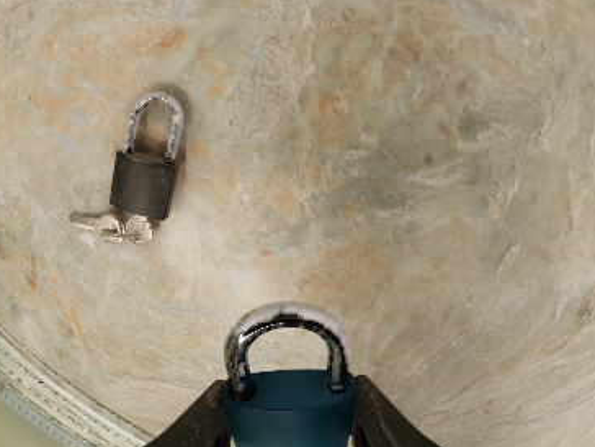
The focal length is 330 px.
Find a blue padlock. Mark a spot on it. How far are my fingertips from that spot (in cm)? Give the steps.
Where the fingertips would meet: pixel (290, 394), depth ≈ 9.5 cm
Blue padlock: pixel (285, 434), depth ≈ 8.5 cm
Ahead = object depth - fingertip depth = 8.5 - 9.5 = -1.0 cm
Right of the fingertips ≈ -0.1 cm
Down from the fingertips ≈ 0.8 cm
Distance = √(ahead² + right² + down²) = √((-1.0)² + (-0.1)² + 0.8²) = 1.3 cm
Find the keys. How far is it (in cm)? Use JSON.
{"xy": [133, 226], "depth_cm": 15.3}
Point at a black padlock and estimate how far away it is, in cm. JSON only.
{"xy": [146, 179], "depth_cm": 13.6}
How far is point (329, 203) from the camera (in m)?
0.154
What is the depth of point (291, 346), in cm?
19.5
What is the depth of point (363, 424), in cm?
7.4
